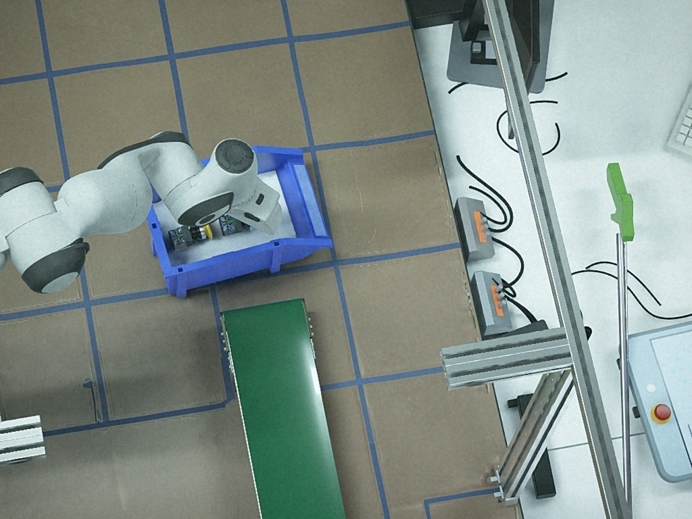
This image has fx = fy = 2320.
estimated depth of the grey box @ (483,291)	14.7 feet
true distance point (648,437) to the blue bin @ (313,217)	2.5 feet
range the grey box @ (483,291) to the yellow-capped button @ (177,234)	2.0 feet
the yellow-capped button @ (177,234) observed depth	14.4 feet
point (336,413) ↔ the green conveyor belt @ (283,409) distance	0.4 feet
distance between point (112,44) and point (184,148)	1.8 feet
depth to the blue bin @ (313,217)	14.5 feet
point (648,437) range from camera	14.5 feet
